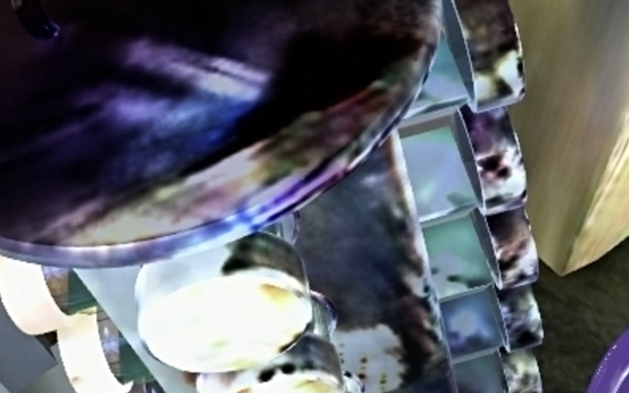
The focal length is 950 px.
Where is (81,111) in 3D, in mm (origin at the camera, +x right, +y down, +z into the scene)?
(-62, -22, 253)

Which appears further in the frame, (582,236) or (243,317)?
(582,236)

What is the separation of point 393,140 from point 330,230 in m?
0.04

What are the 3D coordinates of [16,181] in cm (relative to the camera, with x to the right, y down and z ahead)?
(-7.6, -0.4, 24.5)

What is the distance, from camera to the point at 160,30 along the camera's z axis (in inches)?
10.39

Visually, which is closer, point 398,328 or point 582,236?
point 398,328

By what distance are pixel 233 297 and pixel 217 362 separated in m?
0.03

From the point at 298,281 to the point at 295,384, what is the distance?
0.165ft

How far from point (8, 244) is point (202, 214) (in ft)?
0.16

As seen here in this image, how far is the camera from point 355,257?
0.988 feet

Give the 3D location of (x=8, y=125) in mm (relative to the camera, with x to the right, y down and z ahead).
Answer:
(-82, -19, 257)

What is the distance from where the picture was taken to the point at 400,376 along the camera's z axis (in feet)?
1.19

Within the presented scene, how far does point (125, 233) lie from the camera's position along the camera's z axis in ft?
0.75

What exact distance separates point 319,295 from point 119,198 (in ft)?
0.31

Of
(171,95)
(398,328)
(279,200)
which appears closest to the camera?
(279,200)

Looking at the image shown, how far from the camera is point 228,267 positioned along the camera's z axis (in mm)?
239

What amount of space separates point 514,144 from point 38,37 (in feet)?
0.52

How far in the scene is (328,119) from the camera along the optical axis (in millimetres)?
237

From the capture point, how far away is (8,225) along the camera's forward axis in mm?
238

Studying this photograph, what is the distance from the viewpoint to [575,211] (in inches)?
20.88

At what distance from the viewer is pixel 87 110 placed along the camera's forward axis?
0.25m

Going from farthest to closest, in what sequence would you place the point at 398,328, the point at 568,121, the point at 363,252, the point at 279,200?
the point at 568,121 > the point at 398,328 > the point at 363,252 > the point at 279,200
